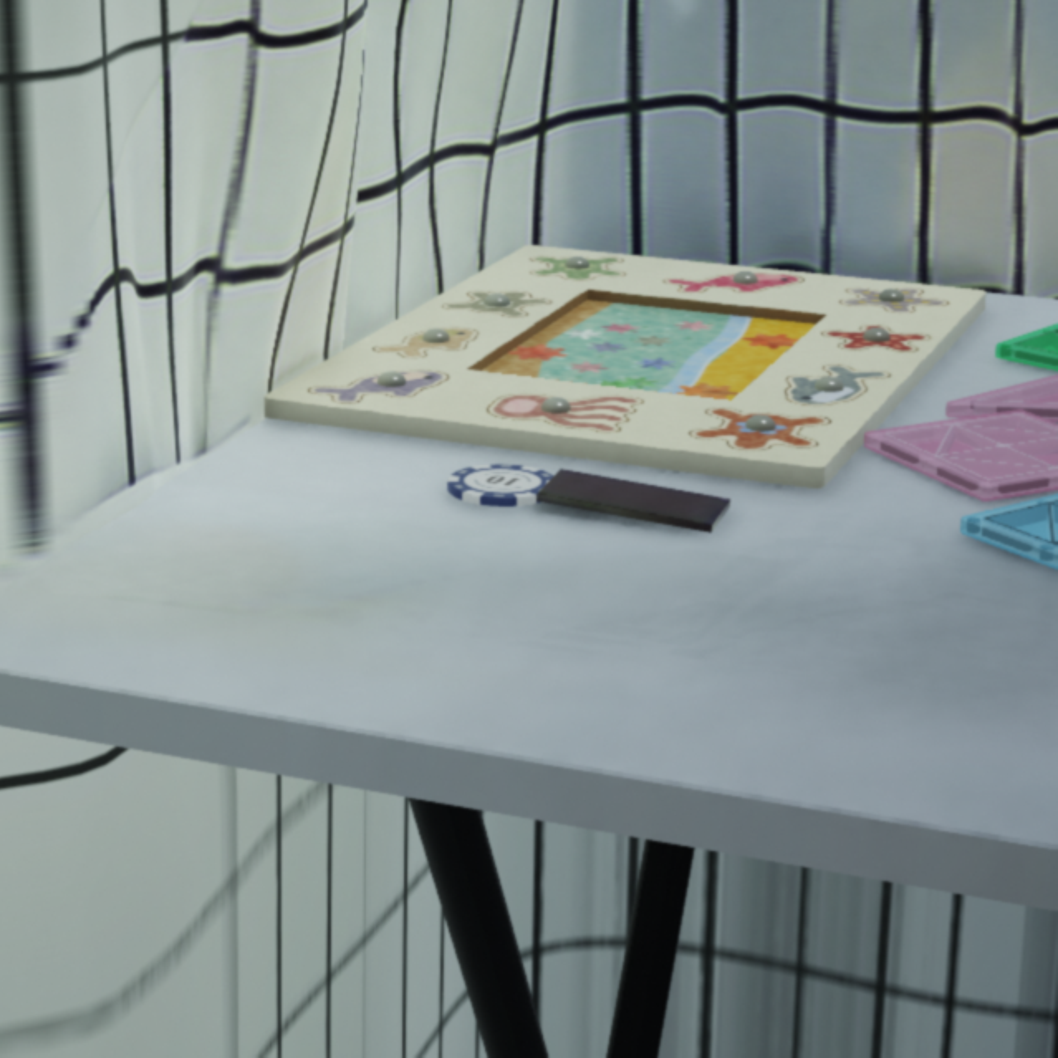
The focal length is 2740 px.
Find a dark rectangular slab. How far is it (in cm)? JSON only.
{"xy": [682, 515], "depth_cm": 94.1}
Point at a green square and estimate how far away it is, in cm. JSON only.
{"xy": [1029, 351], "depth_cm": 114.8}
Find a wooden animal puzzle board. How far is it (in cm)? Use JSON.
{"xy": [527, 355], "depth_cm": 114.6}
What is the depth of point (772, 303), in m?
1.215
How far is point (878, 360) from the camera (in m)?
1.124
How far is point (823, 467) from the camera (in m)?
0.983
